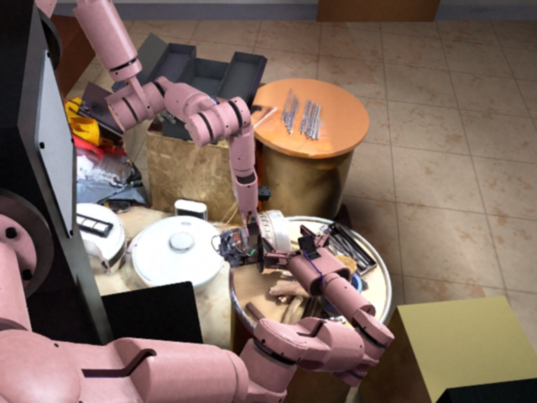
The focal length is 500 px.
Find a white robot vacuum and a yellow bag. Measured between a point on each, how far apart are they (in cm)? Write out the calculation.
White robot vacuum: at (108, 253), depth ≈ 181.5 cm
Yellow bag: at (85, 130), depth ≈ 202.3 cm
Difference across the image ≈ 50.6 cm
Depth difference = 202.3 - 181.5 = 20.8 cm
Straight-line distance = sqrt(difference across the image^2 + depth difference^2) = sqrt(50.6^2 + 20.8^2) = 54.7 cm
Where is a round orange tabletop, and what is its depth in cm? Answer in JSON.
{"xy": [335, 118], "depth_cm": 176.8}
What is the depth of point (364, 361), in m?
0.738
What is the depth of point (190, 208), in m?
1.981
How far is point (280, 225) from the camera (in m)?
1.123
